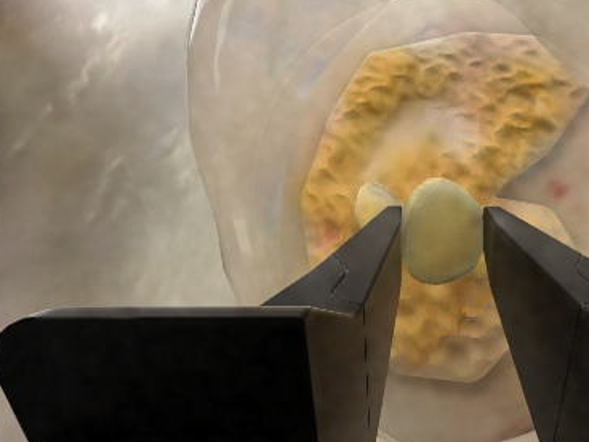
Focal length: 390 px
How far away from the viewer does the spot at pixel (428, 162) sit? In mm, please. about 188 millimeters
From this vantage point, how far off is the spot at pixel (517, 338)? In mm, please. about 76 millimeters
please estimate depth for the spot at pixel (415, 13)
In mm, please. about 230 millimeters
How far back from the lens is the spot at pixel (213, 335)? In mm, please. about 40 millimeters
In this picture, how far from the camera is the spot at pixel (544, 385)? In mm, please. about 65 millimeters
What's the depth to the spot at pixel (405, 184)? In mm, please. about 188 millimeters
